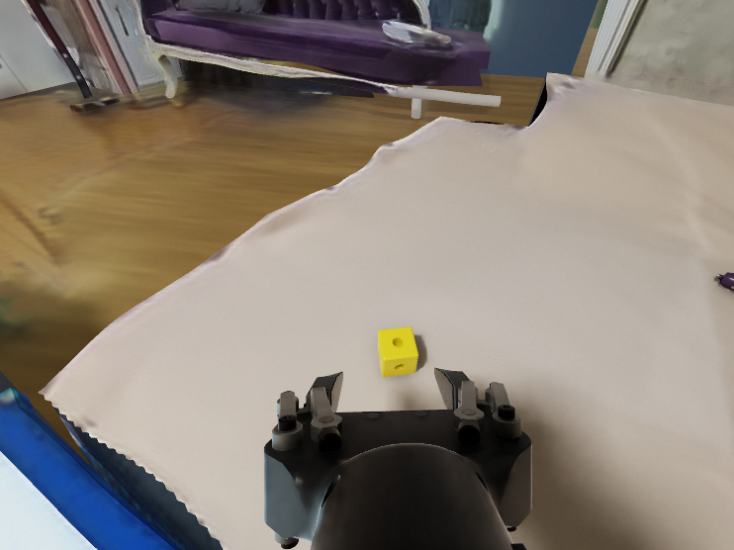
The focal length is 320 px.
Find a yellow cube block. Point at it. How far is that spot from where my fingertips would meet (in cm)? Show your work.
Where the fingertips would meet: pixel (388, 377), depth ≈ 22.9 cm
Yellow cube block: pixel (406, 354), depth ≈ 30.6 cm
Forward = object depth - fingertip depth = 30.6 - 22.9 = 7.7 cm
Right of the fingertips ≈ 1.4 cm
Down from the fingertips ≈ 0.6 cm
Distance = √(forward² + right² + down²) = √(7.7² + 1.4² + 0.6²) = 7.8 cm
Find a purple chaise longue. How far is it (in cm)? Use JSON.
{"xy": [352, 33], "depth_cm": 138.3}
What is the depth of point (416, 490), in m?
0.069
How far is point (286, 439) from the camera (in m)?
0.106
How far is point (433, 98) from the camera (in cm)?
133.5
